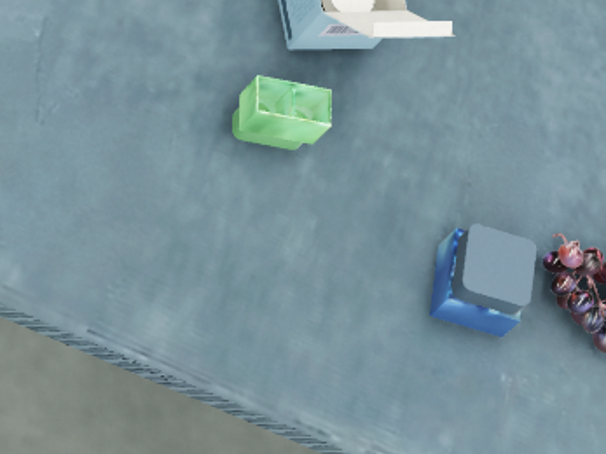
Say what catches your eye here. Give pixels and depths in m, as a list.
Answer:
- blue block [477, 259]: 3.654 m
- green block [273, 119]: 3.639 m

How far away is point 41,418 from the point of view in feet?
14.397

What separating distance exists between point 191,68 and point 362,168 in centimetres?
15.4

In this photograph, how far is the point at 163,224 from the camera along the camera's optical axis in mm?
3627

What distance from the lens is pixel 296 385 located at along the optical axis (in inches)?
142.44

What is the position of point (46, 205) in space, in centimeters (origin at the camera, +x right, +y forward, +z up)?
(-19.2, 359.5, 1.6)

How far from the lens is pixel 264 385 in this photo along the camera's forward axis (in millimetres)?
3608

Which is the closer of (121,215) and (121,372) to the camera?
(121,215)

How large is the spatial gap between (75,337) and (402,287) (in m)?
0.272

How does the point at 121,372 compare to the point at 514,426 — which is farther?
the point at 121,372

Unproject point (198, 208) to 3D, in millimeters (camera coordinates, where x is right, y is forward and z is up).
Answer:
(-79, 3643, 14)

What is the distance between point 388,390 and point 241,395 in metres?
0.121

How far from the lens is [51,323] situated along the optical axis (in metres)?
3.564

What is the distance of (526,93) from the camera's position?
379.7cm

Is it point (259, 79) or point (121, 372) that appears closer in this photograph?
point (259, 79)

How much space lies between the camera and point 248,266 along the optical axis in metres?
3.641

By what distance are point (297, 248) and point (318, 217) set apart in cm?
3.4

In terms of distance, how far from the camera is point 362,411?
3631 millimetres
